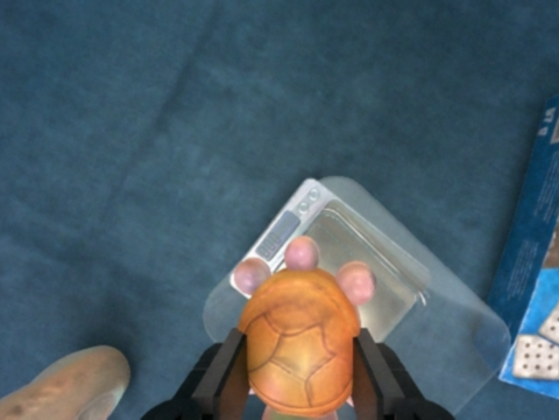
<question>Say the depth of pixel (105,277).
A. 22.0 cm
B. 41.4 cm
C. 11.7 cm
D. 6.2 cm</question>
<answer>A</answer>
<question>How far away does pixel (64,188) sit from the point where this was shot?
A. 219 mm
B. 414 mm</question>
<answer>A</answer>
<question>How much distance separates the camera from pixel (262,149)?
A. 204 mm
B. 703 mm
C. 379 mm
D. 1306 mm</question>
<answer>A</answer>
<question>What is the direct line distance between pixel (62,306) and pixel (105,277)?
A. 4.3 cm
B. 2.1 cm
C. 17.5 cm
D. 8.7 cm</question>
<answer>A</answer>
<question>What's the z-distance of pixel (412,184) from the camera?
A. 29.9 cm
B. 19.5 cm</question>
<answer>B</answer>
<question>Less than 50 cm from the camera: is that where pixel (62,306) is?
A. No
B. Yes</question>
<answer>B</answer>
